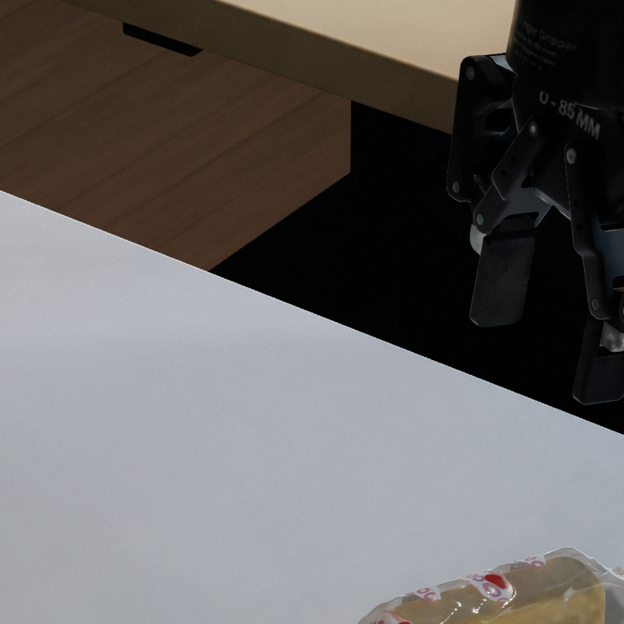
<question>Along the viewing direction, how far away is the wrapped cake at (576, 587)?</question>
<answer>1.55 m</answer>
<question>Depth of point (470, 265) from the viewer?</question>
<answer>2.26 m</answer>
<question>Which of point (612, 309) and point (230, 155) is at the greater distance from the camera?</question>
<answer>Point (230, 155)</answer>
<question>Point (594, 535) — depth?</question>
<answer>1.64 m</answer>
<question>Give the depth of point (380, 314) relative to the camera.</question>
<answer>2.21 m</answer>
